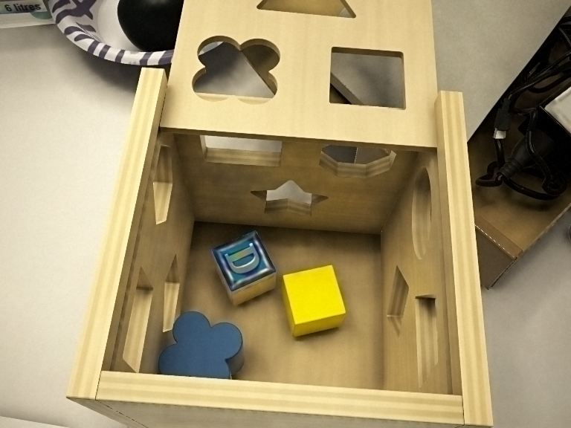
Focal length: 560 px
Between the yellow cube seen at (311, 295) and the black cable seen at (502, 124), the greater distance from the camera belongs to the black cable.
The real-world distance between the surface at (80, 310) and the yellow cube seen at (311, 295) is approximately 6 inches.
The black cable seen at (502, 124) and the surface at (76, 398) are 12 inches apart.
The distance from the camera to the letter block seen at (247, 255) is 13 inches.
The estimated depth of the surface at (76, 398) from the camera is 7 inches.
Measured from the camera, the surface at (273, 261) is 14 inches away.
